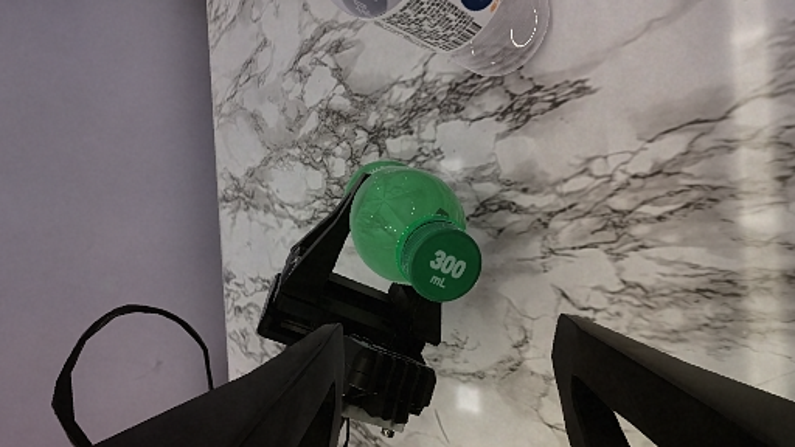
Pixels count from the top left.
the surface at (679,264) left/right of gripper:
Right.
Wrist image vertical direction from the tool axis for the green bottle seen at (392,188):
Up.
Euclidean distance to the green bottle cap seen at (457,266) from fingertips:
58 mm.
the surface at (592,287) distance (gripper tips):
201 mm.
gripper approach offset of the green bottle seen at (392,188):
104 mm.
measured fingertip distance to the surface at (730,332):
209 mm.
